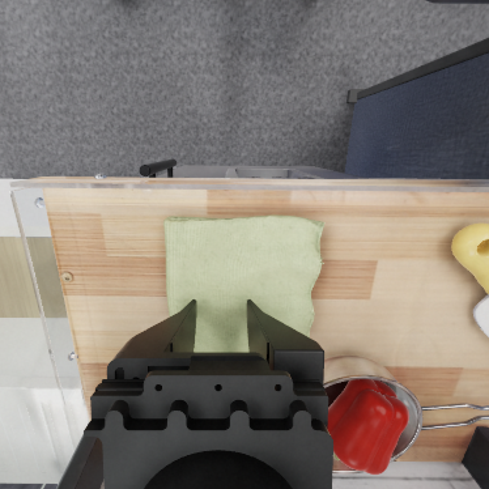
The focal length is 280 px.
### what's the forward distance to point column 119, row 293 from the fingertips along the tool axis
That'd be 1.3 cm.

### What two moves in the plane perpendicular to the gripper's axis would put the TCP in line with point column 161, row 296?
Correction is 4.3 cm to the left and 0.5 cm up.

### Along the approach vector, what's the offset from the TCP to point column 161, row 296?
About 1.3 cm, forward only.

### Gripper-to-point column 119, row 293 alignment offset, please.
Jog 7.3 cm to the left and 0.7 cm up.

